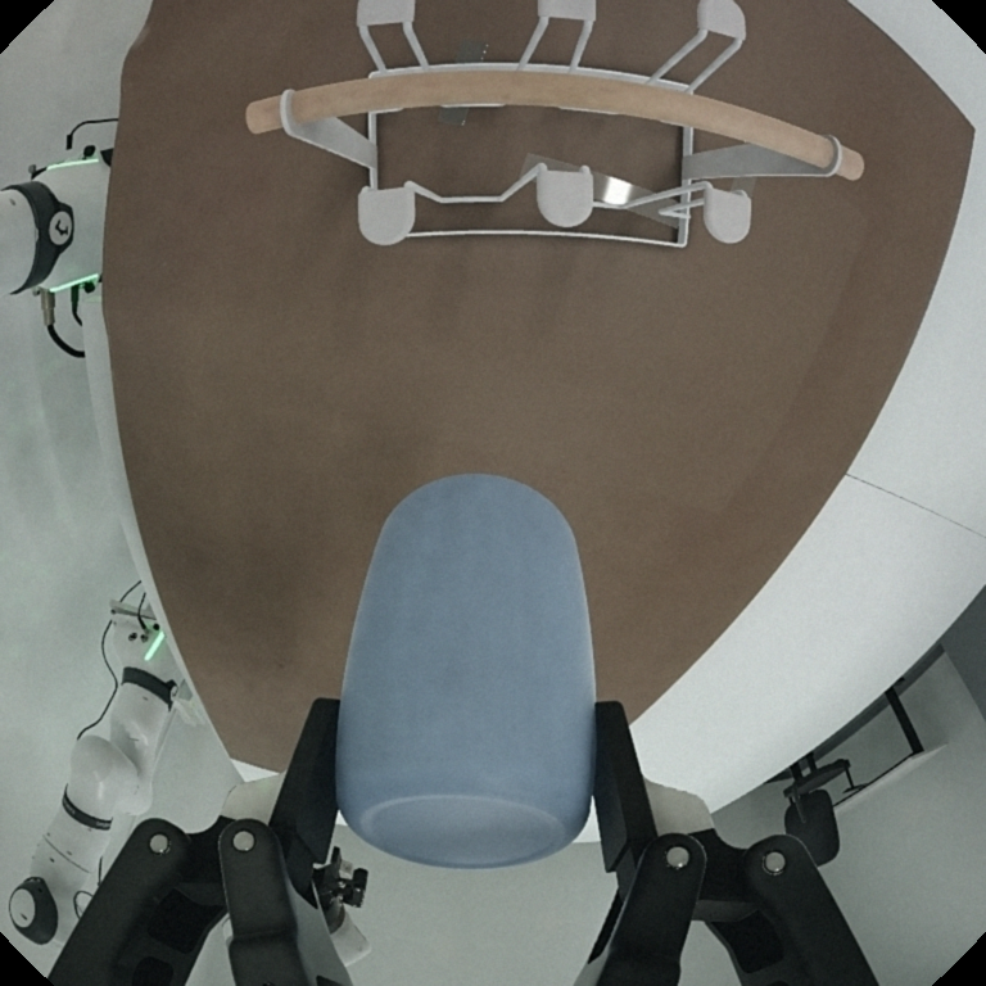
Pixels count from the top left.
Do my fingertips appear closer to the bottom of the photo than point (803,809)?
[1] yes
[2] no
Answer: [2]
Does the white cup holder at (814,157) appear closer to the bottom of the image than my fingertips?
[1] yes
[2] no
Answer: [2]
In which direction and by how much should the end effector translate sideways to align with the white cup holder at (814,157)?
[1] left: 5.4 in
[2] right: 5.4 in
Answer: [2]
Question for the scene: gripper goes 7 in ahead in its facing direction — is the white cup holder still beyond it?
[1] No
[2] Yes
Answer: [1]
